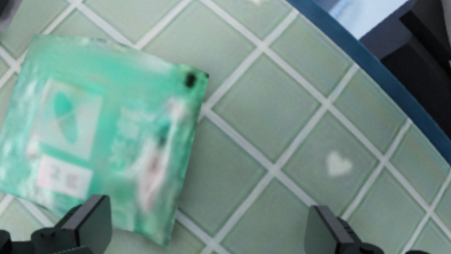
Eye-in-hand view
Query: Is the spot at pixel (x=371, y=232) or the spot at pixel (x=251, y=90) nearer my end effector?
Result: The spot at pixel (x=251, y=90)
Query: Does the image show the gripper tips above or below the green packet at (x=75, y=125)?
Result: Below
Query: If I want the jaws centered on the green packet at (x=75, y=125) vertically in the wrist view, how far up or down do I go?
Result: 1.5 inches up
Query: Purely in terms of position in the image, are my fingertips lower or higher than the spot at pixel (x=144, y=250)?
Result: Higher
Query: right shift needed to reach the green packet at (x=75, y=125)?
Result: No
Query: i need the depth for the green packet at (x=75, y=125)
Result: ~6.6 inches
